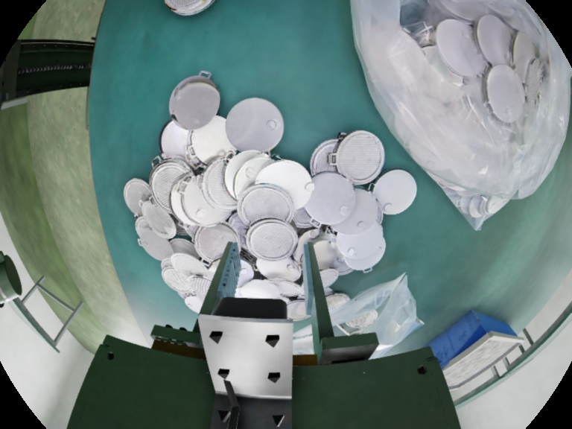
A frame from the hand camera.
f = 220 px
the spot at column 478, row 209 L/R of the fingertips: right
claw alignment to the metal disc @ column 262, row 243: 0.7 cm to the left, then 0.1 cm up
gripper line to the spot at column 194, row 227, vertical (wrist cam): 0.5 cm up
remaining stroke from fingertips to the spot at column 150, row 246: 3.4 cm
